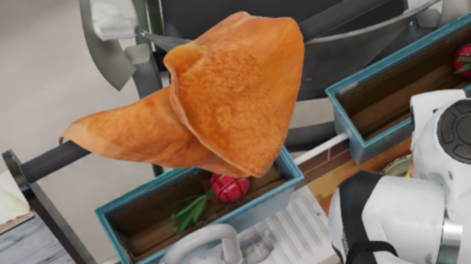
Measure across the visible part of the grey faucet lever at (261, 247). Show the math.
True size ~ 5.0 cm
Endpoints: (244, 262), (271, 239)
Size in the image = sqrt((271 - 244)**2 + (262 - 239)**2) = 35 px
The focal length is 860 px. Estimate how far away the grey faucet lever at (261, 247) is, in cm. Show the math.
Distance = focal length * true size / size in the image = 860 * 5.0 / 35 = 122.9 cm
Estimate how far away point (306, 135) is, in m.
1.491
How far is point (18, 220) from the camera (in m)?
0.800
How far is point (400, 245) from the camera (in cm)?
86.8
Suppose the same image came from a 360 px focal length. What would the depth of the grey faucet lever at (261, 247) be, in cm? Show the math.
Distance = focal length * true size / size in the image = 360 * 5.0 / 35 = 51.4 cm
